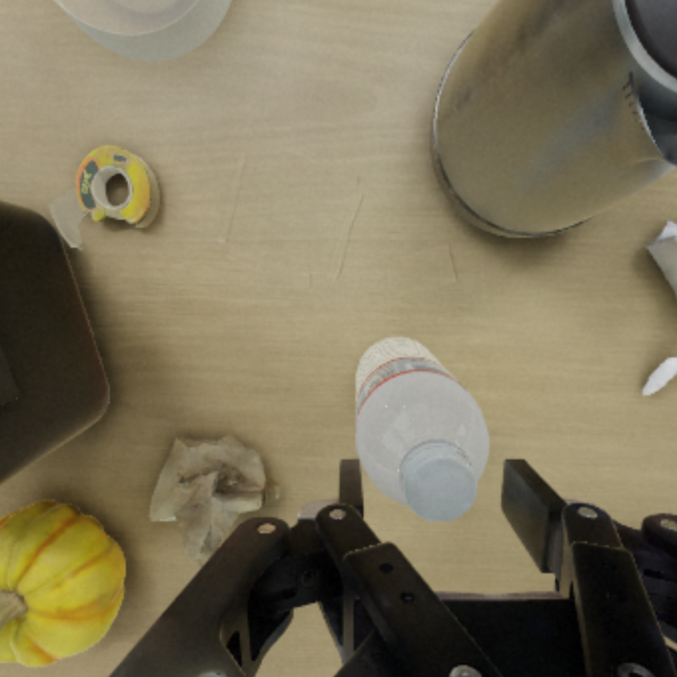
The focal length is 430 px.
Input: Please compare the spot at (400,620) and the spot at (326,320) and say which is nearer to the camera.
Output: The spot at (400,620) is nearer.
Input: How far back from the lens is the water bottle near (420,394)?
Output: Approximately 18 centimeters.
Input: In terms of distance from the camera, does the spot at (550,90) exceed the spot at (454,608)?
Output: Yes.
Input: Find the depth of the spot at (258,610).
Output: About 11 centimeters.
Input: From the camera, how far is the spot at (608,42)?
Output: 15 centimeters or so.
